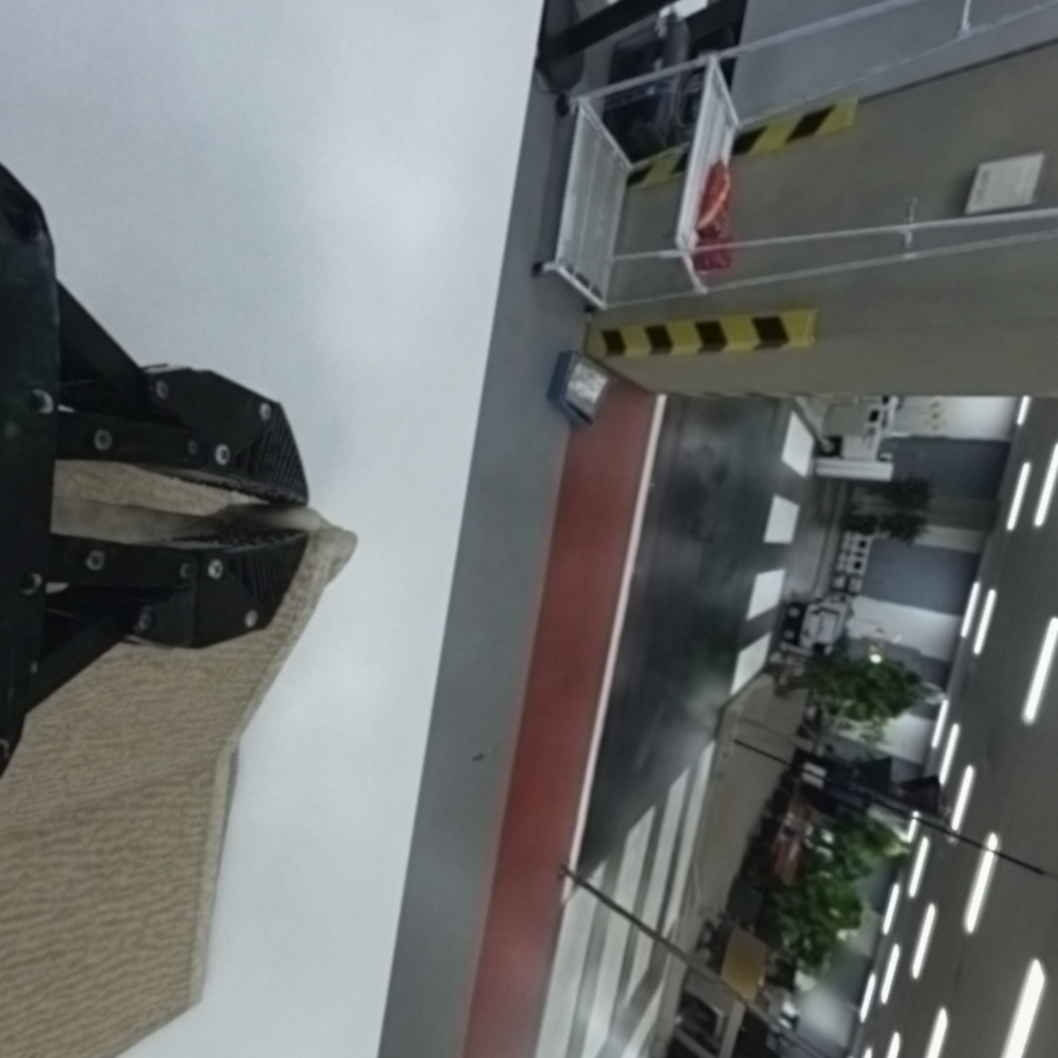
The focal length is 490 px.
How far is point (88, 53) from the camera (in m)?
0.224
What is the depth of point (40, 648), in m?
0.089
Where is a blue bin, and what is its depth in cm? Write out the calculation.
Position in the image: (583, 393)
Edge pixels: (553, 375), (605, 401)
Apparent size = sqrt((605 - 553)^2 + (401 - 375)^2) = 58 px
True size ≈ 24.3 cm
Depth = focal length * true size / apparent size = 490 * 24.3 / 58 = 205.3 cm
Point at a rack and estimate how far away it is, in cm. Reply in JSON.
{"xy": [590, 255], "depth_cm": 182.2}
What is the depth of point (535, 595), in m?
2.111
